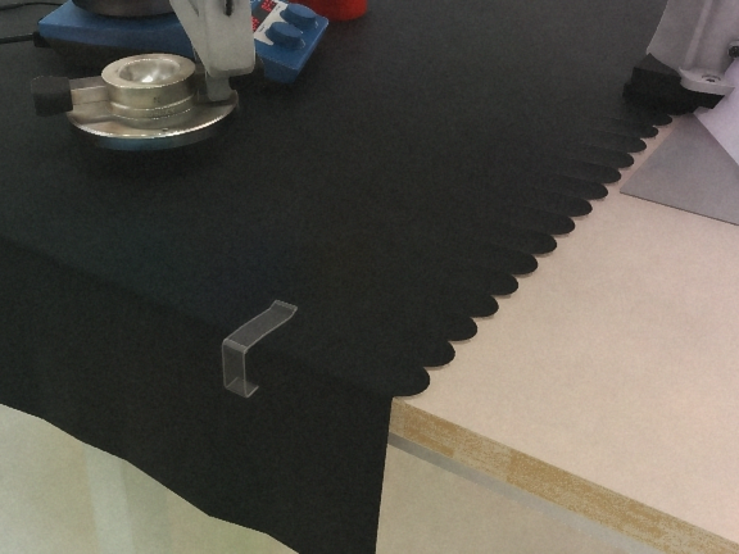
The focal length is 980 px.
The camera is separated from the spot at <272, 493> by 67.8 centimeters.
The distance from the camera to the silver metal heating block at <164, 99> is 78.5 centimeters.
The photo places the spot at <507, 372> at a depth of 61.1 centimeters.
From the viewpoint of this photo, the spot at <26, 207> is 76.6 centimeters away.
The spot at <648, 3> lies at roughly 125.9 centimeters from the camera.
